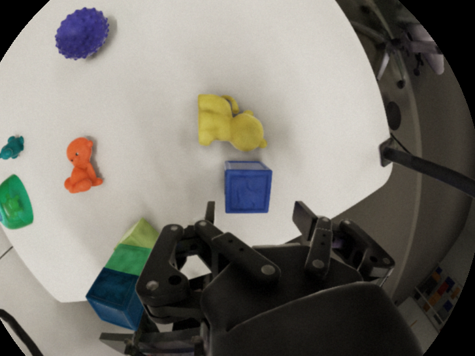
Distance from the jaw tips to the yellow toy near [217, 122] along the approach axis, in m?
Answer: 0.06
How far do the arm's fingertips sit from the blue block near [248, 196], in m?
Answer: 0.04
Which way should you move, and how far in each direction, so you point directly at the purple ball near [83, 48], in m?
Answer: left 0.22 and up 0.21
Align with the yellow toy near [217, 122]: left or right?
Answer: left
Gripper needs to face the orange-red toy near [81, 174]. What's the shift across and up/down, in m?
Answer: left 0.24 and up 0.02
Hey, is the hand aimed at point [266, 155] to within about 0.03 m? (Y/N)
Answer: N
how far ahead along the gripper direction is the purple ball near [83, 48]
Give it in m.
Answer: 0.04
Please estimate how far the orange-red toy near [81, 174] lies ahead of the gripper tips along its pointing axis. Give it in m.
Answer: 0.05
